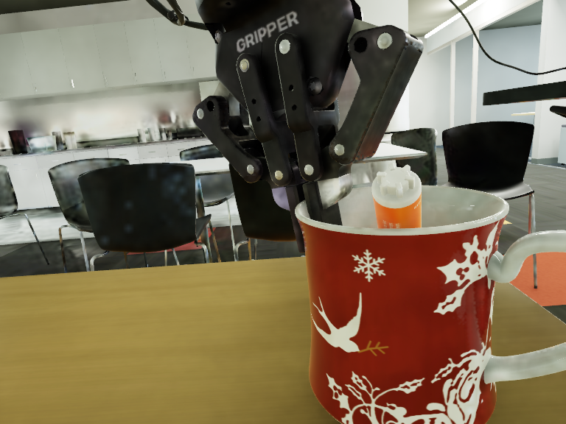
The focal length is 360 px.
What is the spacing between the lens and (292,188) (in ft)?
0.614

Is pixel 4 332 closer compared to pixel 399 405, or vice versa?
pixel 399 405

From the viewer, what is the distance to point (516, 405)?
0.647ft

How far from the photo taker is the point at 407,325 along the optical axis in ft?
0.448

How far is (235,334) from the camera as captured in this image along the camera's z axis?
0.946 feet

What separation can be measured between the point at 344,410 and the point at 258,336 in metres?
0.136

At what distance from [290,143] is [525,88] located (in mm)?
385

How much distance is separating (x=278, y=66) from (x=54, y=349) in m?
0.285

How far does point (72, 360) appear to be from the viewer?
273 mm

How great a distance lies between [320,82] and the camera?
16.5 centimetres

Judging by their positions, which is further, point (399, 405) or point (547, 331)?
point (547, 331)

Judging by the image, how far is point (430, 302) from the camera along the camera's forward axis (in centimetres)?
13.3

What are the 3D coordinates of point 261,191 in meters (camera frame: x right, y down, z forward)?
(-0.083, -0.080, 1.411)

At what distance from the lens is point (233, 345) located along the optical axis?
0.274 m

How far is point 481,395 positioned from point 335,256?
8.6 centimetres

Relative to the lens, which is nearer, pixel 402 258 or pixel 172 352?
pixel 402 258

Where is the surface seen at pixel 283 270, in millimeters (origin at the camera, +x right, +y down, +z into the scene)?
(0, 67, 406)
